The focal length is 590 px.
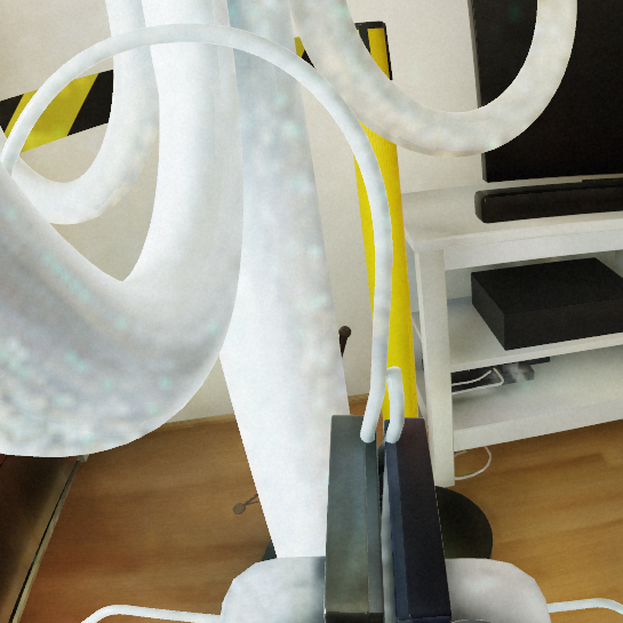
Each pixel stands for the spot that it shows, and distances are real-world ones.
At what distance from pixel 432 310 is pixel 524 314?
214 mm

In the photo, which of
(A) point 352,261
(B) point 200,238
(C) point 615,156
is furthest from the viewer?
(A) point 352,261

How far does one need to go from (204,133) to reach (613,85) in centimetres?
128.5

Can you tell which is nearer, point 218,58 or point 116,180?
point 218,58

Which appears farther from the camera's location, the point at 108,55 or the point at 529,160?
the point at 529,160

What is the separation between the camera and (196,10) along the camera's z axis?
0.109 m

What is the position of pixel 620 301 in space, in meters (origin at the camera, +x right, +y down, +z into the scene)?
(0.679, -0.039, 1.178)

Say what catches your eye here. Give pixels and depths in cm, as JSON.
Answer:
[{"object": "white wire", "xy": [383, 308], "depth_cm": 7.1}]

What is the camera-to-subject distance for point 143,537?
1.336 meters

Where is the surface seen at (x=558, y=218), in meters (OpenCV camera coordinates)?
(0.488, -0.196, 1.096)

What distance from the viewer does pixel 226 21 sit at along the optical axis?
11.5 cm

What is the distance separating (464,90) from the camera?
1.378 m

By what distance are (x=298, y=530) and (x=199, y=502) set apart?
1.328 meters

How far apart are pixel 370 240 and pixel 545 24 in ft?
2.181

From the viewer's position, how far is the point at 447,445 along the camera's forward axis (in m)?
1.276

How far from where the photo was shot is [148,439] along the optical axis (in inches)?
68.30

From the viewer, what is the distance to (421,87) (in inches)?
54.21

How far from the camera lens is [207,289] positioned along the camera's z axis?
0.243 ft
